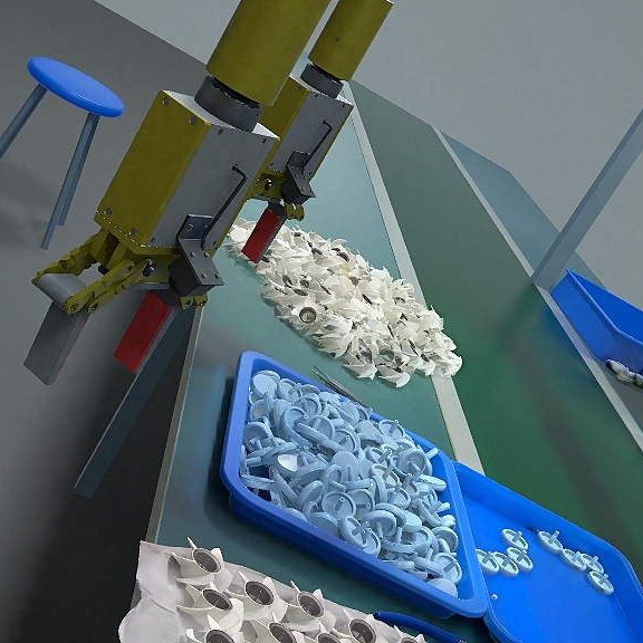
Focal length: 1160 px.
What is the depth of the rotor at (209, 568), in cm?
81.6
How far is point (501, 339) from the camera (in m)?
2.057
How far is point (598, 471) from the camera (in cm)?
166.7
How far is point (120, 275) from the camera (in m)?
0.718
